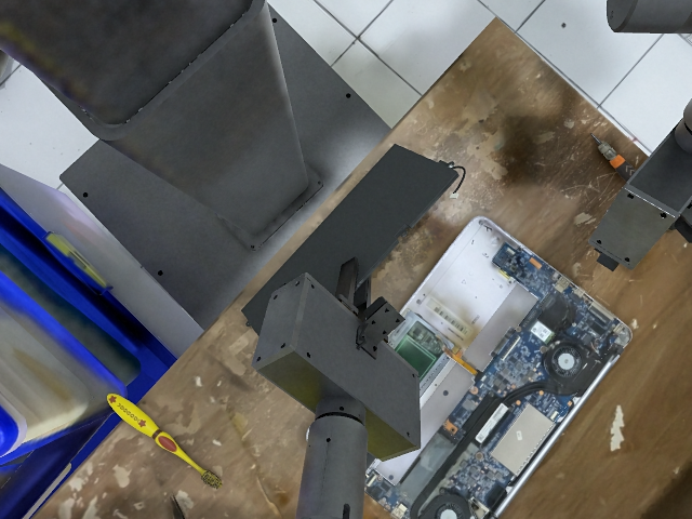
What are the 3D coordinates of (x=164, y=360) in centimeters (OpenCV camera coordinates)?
(-32.4, 18.1, 94.7)

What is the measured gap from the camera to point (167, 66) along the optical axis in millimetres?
339

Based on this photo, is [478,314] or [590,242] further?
[478,314]

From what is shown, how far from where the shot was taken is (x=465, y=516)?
60.6 cm

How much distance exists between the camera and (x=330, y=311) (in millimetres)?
450

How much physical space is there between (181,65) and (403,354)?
15.83 inches

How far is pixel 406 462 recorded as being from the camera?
615 mm

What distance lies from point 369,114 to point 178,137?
0.64 metres

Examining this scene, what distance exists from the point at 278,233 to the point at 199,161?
506 millimetres

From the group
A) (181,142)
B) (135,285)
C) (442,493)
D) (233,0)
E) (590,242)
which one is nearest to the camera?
(233,0)

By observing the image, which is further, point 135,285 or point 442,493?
point 135,285

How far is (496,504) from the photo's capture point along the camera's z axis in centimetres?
61.0

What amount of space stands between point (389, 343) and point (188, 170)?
11.81 inches

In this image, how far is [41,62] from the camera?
10.12 inches

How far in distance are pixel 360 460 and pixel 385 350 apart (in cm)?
12.5

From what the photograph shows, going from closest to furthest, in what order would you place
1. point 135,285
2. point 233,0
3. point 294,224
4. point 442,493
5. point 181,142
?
point 233,0 < point 181,142 < point 442,493 < point 294,224 < point 135,285

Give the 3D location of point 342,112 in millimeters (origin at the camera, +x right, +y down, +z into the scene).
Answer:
(-7, -276, 1000)

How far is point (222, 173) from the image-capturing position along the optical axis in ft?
1.81

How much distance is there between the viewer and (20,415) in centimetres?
51.7

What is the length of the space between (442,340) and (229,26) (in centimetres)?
41.3

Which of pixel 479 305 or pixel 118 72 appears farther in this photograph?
pixel 479 305

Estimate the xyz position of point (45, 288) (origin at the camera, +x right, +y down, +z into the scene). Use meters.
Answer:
(-0.506, 0.048, 0.894)

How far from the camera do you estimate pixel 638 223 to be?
0.42m
